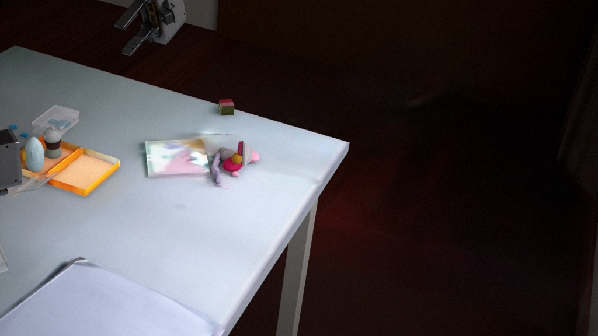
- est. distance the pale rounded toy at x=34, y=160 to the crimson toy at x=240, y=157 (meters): 0.41
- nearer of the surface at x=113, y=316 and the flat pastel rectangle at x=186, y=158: surface at x=113, y=316
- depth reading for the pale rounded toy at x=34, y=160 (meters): 1.57
